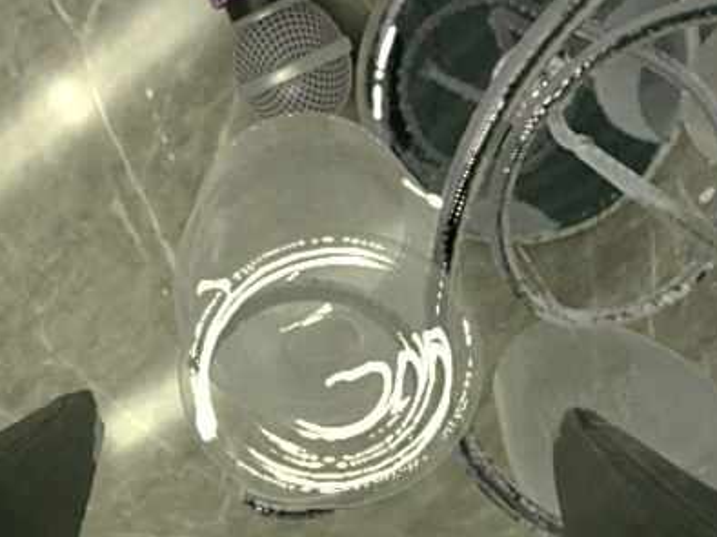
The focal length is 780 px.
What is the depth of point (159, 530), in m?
0.451
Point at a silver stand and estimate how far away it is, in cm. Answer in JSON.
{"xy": [552, 139], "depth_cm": 33.8}
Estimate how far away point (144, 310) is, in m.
0.397
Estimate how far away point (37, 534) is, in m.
0.122
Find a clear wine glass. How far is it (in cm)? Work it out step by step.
Location: (312, 392)
Edges: (180, 353), (443, 271)
Size in the image = sqrt((443 - 180)**2 + (353 - 271)**2) = 275 px
Physical size ~ 4.8 cm
Depth = focal length * physical size / size in the image = 780 * 4.8 / 275 = 13.6 cm
